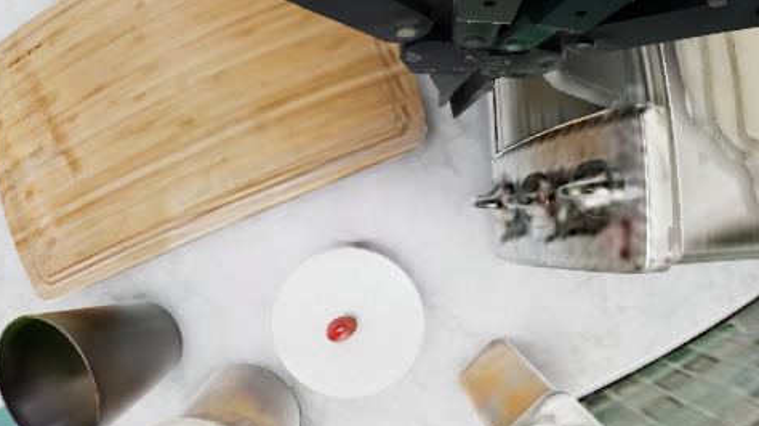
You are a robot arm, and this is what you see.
- Cam-frame gripper up/down to face the silver toaster oven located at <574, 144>: down
- Cam-frame gripper up/down to face the white lid located at <359, 311>: down
- Cam-frame gripper up/down to face the dark cup located at <53, 377>: down
- Cam-frame gripper up/down to face the jar located at <236, 399>: down
- Cam-frame gripper up/down to face the surface at <426, 178>: down
